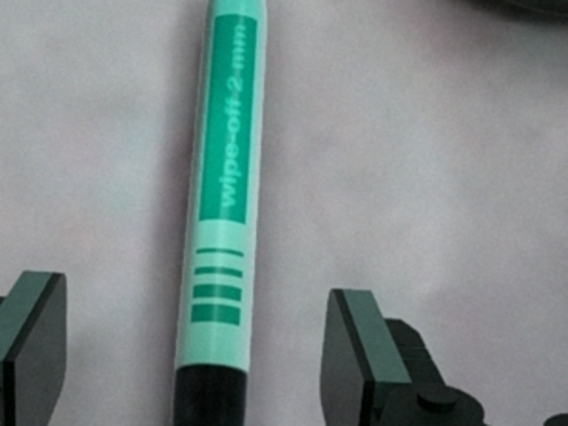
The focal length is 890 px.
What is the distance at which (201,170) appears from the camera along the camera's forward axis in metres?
0.207

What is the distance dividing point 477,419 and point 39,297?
0.226 feet

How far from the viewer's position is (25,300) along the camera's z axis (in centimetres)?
13.6

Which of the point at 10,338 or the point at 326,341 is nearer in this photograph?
the point at 10,338

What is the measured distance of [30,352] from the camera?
126 mm

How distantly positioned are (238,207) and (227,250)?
0.44 inches

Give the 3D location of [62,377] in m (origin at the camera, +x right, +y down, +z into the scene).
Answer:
(-0.039, 0.029, 0.154)

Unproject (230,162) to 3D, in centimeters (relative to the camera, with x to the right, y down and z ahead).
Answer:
(-1.2, -1.2, 20.6)

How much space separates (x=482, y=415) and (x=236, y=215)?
3.92 inches

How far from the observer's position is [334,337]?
147mm

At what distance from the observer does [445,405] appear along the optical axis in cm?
11.1

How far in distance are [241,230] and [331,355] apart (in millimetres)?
58

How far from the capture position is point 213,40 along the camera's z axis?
22.1 cm

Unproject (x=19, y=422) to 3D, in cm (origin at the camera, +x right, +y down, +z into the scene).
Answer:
(-3.7, 2.9, 12.1)

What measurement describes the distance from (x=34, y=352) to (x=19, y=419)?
11 millimetres

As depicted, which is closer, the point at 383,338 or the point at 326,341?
the point at 383,338

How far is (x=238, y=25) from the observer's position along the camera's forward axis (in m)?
0.222

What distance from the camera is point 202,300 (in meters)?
0.192

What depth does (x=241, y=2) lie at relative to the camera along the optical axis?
225mm
